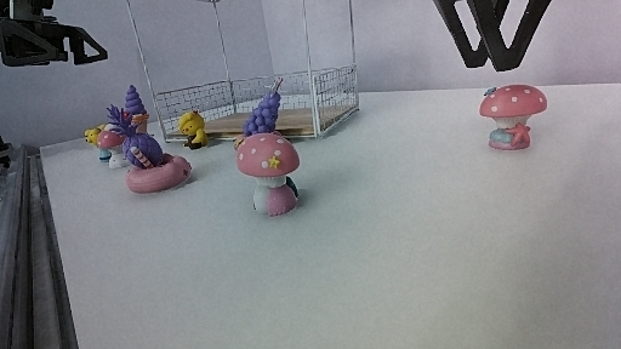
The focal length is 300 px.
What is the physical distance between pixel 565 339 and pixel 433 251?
0.059 m

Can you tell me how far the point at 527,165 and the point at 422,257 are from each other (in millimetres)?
149

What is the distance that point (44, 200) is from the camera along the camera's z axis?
0.410 m

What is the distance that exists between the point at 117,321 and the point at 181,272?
0.036 meters

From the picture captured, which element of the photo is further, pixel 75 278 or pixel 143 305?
pixel 75 278

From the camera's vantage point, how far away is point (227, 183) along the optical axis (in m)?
0.289

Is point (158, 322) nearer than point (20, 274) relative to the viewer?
Yes

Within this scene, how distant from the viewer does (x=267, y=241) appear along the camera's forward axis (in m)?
0.181

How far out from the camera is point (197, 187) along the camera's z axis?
0.956 ft

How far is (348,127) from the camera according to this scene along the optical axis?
442 mm

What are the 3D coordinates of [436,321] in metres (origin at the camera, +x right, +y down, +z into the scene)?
(0.048, 0.056, 0.113)

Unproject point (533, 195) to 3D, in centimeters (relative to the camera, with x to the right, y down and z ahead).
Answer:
(14.1, 1.3, 18.8)

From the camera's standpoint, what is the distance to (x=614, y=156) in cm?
22.4

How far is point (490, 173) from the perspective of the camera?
0.743 feet

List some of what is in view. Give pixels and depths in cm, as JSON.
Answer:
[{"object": "pink mushroom toy", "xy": [262, 159], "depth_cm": 18.9}, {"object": "yellow toy", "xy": [198, 137], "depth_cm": 43.6}, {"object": "white wire shelf", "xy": [315, 121], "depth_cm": 38.9}, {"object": "purple pineapple toy", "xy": [148, 162], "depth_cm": 28.6}]

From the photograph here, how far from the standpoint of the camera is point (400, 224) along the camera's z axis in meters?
0.178

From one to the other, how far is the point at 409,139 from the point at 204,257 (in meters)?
0.257

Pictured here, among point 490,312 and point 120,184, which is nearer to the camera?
point 490,312
